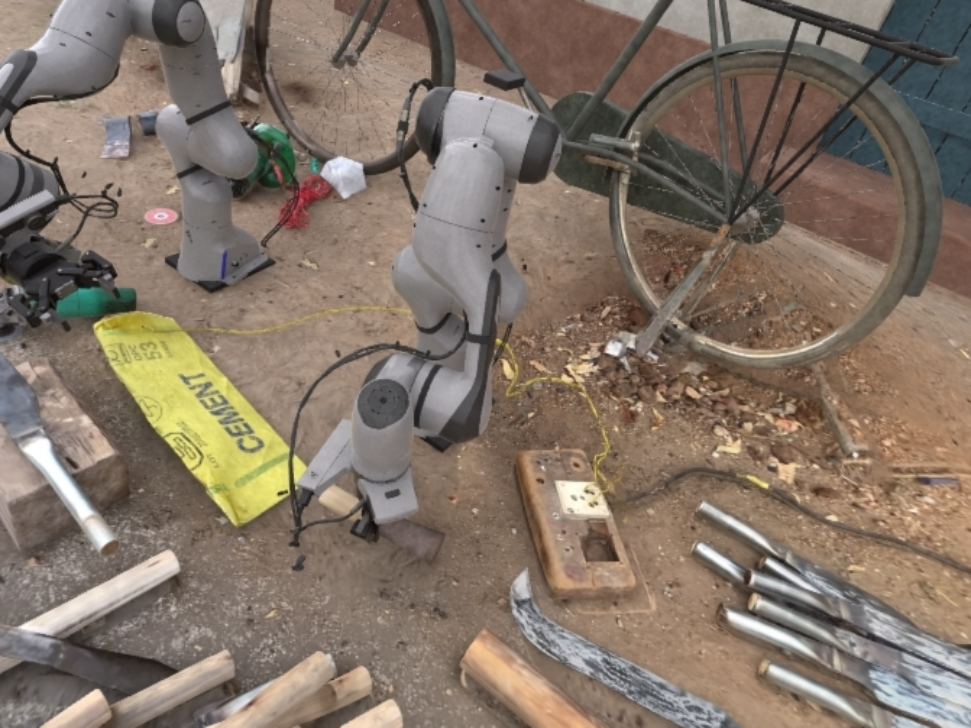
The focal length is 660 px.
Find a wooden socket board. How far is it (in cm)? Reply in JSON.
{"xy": [585, 533], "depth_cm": 120.4}
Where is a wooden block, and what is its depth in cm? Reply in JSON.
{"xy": [10, 479], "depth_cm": 96.4}
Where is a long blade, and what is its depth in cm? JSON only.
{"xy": [104, 673], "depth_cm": 86.6}
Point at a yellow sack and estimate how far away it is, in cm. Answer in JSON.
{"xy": [245, 443], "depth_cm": 122.0}
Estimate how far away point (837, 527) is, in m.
1.412
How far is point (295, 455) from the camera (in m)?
1.248
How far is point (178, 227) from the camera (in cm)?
178.8
